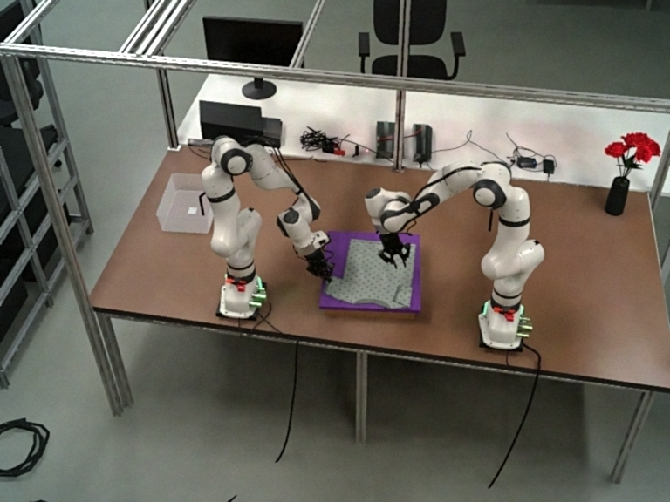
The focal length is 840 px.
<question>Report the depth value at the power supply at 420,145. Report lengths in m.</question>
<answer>4.31m</answer>
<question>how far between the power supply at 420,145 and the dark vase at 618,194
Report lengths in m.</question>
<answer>1.01m</answer>
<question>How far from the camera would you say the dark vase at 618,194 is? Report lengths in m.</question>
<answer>3.86m</answer>
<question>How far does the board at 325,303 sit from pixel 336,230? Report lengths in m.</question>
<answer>0.55m</answer>
